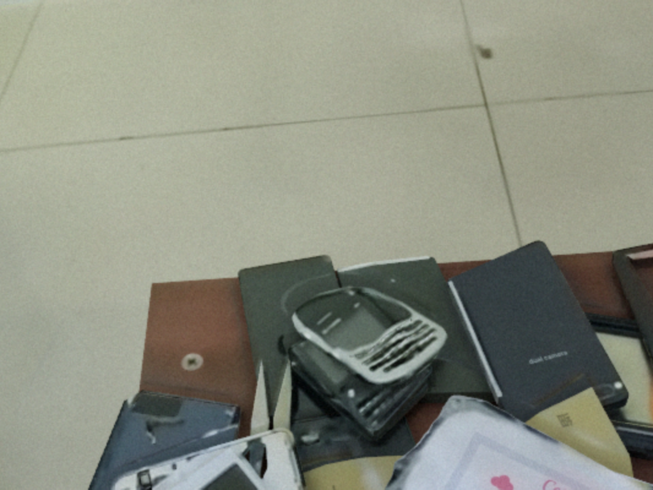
(1) What depth does the camera see the spot at pixel (x=186, y=202) at? Use a full sentence.
Solution: Relative to the camera, the spot at pixel (x=186, y=202) sits at a depth of 96.0 cm.
(2) Can you see whether the pale pointed tweezers at (x=260, y=406) or the spot at pixel (x=413, y=31) is farther from the camera? Use a full sentence.
Solution: Checking the pale pointed tweezers at (x=260, y=406) against the spot at pixel (x=413, y=31), the farther from the camera turns out to be the spot at pixel (x=413, y=31).
(3) What distance separates the spot at pixel (x=124, y=380) from the camera? Use a full sentence.
Solution: The spot at pixel (x=124, y=380) lies at roughly 79.5 cm from the camera.
(4) In this photo, does the spot at pixel (x=402, y=293) lie less than 120 cm from the point the shot was taken from? True or false?
Solution: True
